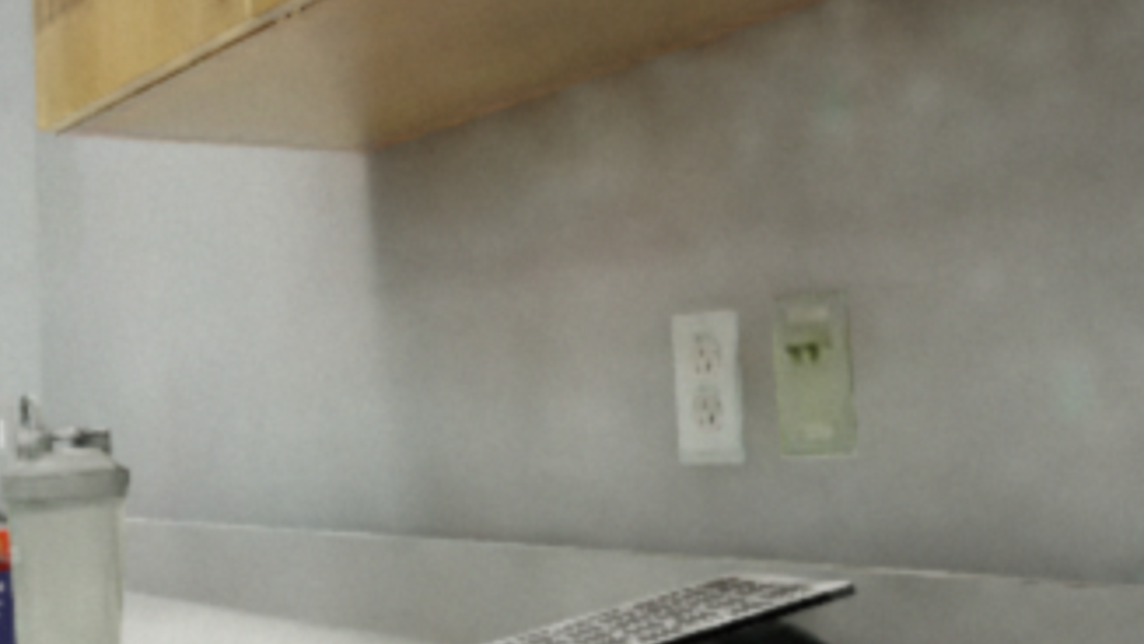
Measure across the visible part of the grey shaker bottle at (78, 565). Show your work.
Real size ≈ 8.2 cm
Edges: (10, 565), (125, 565)
Size in the image = 125 − 10 = 115 px
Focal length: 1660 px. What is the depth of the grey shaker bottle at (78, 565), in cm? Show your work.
Depth = focal length × real size / size in the image = 1660 × 8.2 / 115 = 118.4 cm
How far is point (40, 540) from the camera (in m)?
1.17
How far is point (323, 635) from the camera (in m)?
1.69
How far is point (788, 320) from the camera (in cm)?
117.6
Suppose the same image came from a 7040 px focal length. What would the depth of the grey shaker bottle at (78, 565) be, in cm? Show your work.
Depth = focal length × real size / size in the image = 7040 × 8.2 / 115 = 502.0 cm
